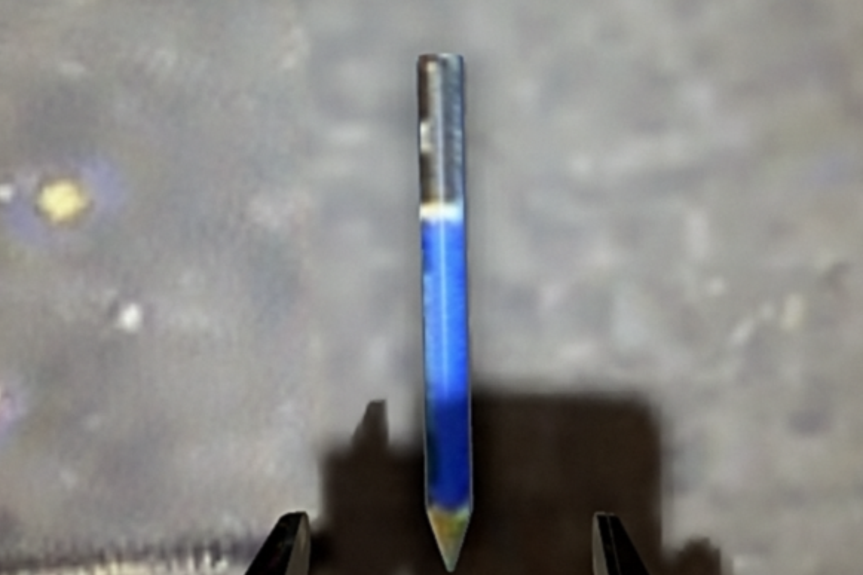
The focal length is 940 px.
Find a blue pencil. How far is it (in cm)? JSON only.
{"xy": [441, 312], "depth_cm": 16.4}
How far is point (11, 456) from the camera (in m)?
0.172
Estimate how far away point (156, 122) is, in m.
0.172
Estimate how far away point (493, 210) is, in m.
0.173
